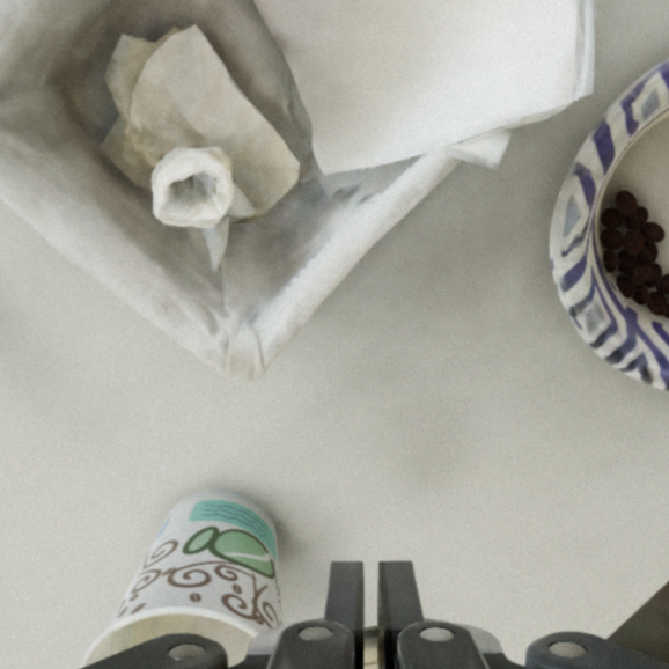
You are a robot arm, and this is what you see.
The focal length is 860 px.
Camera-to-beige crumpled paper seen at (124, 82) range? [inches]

That's 13.4 inches.

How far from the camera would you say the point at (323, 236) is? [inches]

Close to 14.1 inches.

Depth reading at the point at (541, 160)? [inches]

That's 15.1 inches.

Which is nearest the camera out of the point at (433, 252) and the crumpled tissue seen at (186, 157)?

The crumpled tissue seen at (186, 157) is in front.

